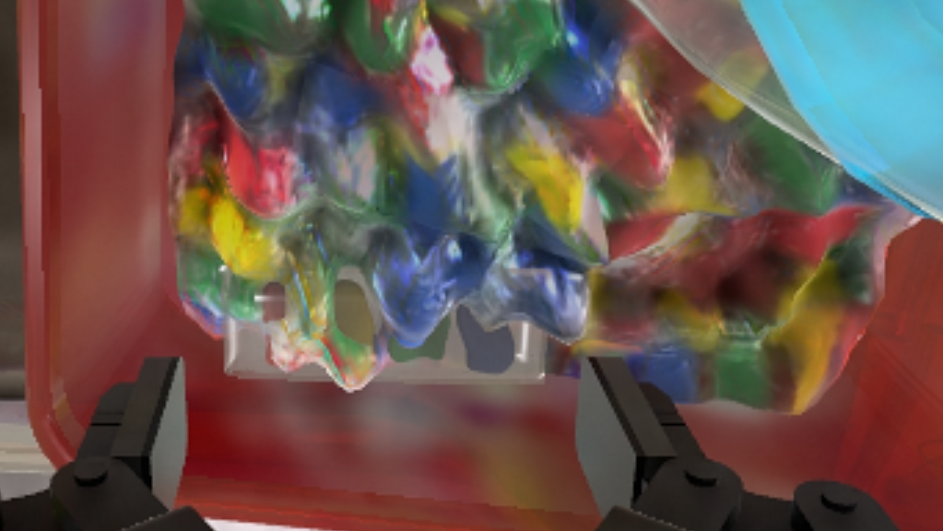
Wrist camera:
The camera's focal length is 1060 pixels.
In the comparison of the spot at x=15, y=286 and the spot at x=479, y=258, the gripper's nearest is the spot at x=479, y=258.
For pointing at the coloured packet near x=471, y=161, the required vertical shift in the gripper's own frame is up.
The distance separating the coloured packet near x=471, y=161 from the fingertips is 5 cm.
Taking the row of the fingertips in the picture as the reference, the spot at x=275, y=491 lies below it.
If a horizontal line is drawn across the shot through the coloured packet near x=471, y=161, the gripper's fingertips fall below it.
